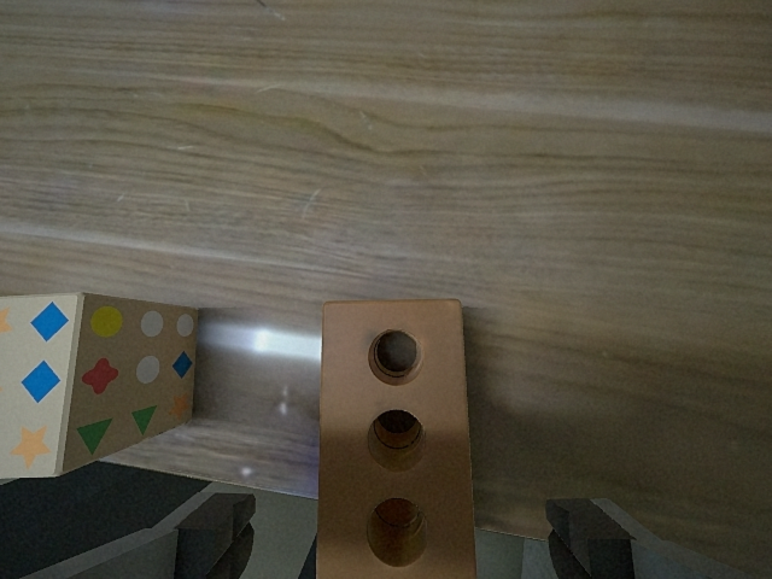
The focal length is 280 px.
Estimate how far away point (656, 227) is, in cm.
14.5
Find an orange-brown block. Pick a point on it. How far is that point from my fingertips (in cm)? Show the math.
Where the fingertips would meet: at (397, 521), depth ≈ 7.6 cm
Orange-brown block: at (431, 538), depth ≈ 9.3 cm
Forward = object depth - fingertip depth = 9.3 - 7.6 = 1.7 cm
Right of the fingertips ≈ 1.2 cm
Down from the fingertips ≈ 1.9 cm
Distance = sqrt(forward^2 + right^2 + down^2) = sqrt(1.7^2 + 1.2^2 + 1.9^2) = 2.8 cm
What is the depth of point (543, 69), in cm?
16.3
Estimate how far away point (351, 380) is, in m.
0.10
